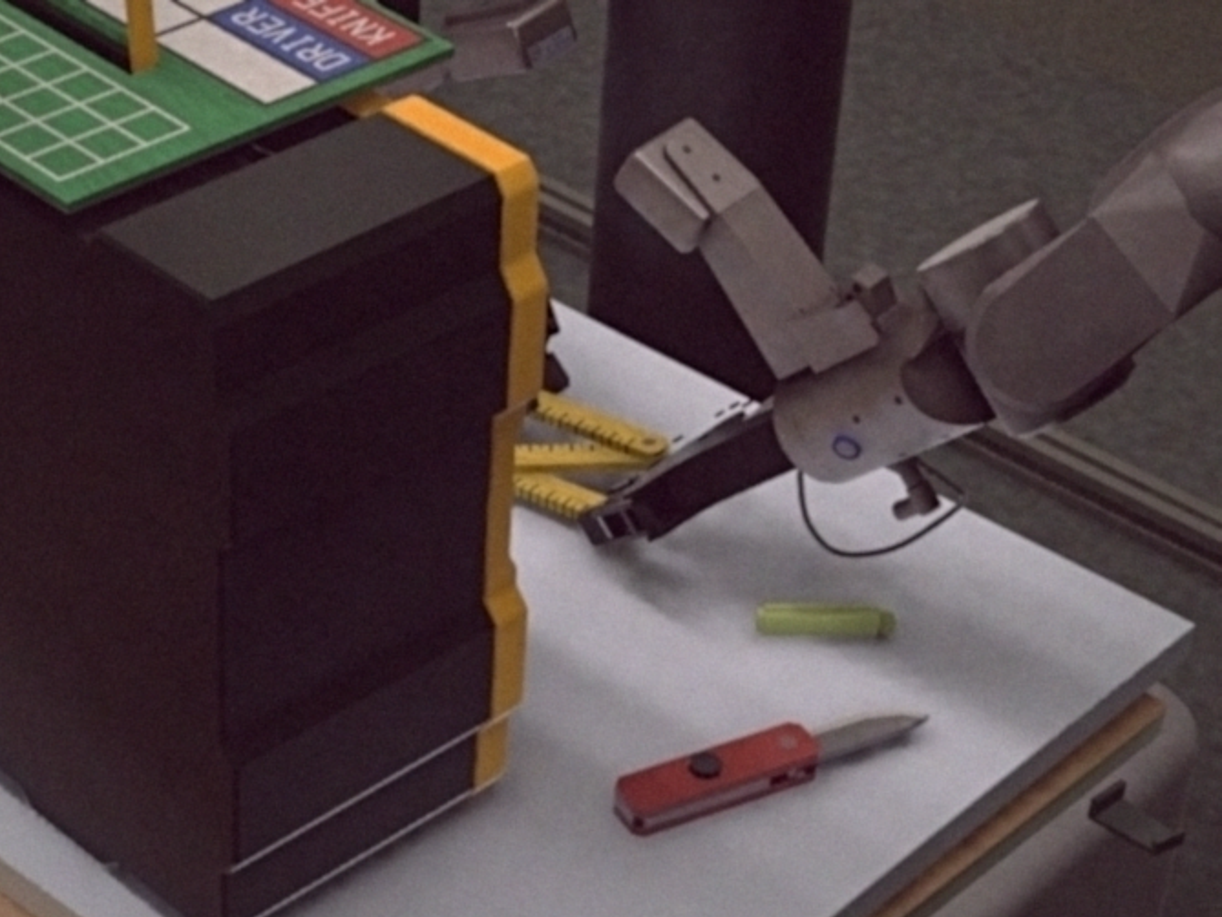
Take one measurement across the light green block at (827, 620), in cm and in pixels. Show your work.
True size: about 6.5 cm
Endpoints: (756, 620), (896, 620)
Size in pixels = 896 - 756 = 140 px
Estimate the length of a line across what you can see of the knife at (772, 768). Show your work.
True size: about 2.8 cm
Endpoints: (759, 730), (780, 792)
Size in pixels = sqrt((780 - 759)^2 + (792 - 730)^2) = 65 px
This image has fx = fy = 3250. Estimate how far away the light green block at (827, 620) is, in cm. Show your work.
Distance from the camera = focal length * true size / size in pixels = 3250 * 6.5 / 140 = 150.9 cm
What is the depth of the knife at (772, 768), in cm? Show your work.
Distance from the camera = focal length * true size / size in pixels = 3250 * 2.8 / 65 = 140.0 cm
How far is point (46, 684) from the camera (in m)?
1.318
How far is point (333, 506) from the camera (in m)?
1.217
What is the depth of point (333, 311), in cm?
116.5
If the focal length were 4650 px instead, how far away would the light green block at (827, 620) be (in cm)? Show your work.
Distance from the camera = focal length * true size / size in pixels = 4650 * 6.5 / 140 = 215.9 cm
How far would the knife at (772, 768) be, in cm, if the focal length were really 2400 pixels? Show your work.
Distance from the camera = focal length * true size / size in pixels = 2400 * 2.8 / 65 = 103.4 cm
